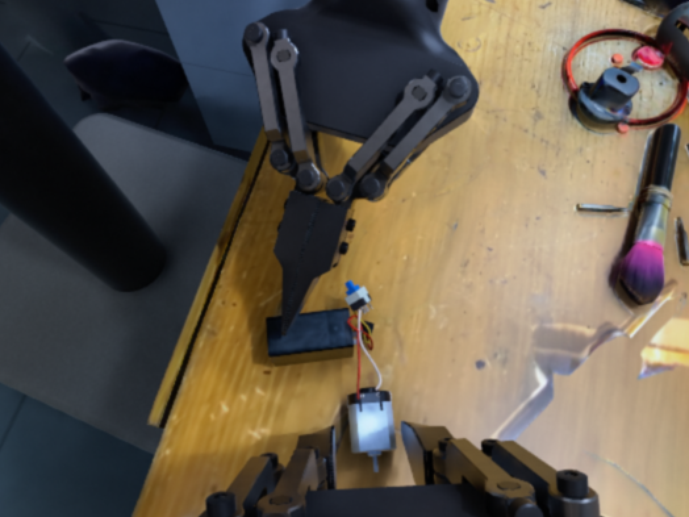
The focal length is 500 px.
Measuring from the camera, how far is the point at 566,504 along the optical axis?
0.106 metres

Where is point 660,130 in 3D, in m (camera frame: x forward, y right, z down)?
(0.285, 0.180, -0.073)

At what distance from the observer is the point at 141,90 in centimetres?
110.8

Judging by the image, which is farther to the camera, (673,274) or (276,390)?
(673,274)

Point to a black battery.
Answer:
(320, 345)

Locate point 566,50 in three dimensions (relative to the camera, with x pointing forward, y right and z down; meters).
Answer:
(0.321, 0.142, -0.134)

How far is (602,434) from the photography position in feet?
0.758

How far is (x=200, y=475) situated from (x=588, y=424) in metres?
0.180

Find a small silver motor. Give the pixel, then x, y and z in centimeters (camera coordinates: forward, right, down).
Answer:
(371,415), at (22.0, 1.2, 6.9)

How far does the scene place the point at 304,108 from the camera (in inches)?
7.47

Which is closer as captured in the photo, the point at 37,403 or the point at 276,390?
the point at 276,390

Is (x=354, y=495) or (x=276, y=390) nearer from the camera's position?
(x=354, y=495)

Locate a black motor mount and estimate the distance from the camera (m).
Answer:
[602,100], 0.288 m

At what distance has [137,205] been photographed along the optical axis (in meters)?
0.973

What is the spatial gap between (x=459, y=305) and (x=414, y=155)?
3.43 inches

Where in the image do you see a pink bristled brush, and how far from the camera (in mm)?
(643, 253), 252 mm

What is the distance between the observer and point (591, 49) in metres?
0.321

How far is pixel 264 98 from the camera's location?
185 mm

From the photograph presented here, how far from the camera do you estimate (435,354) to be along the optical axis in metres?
0.245

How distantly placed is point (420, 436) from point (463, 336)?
0.081 meters

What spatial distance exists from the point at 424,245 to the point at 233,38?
86.0 centimetres
